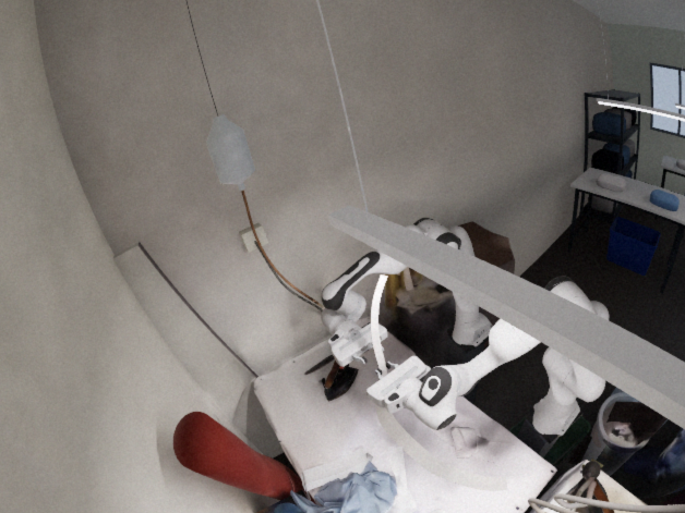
Q1. From where the camera is, is the black steam iron at (335, 377) the more distant one compared to the long curved strip at (412, 447)? (yes/no)
A1. Yes

Q2. Can you tell how far the spot at (403, 434) is from the camera, in centimeters?
A2. 110.1

Q3. Who's farther from the camera here, the spot at (355, 491) or the spot at (345, 465)?
A3. spot at (345, 465)

Q4. Report the depth value at the spot at (289, 511). I need it in centimeters.
A4. 82.2

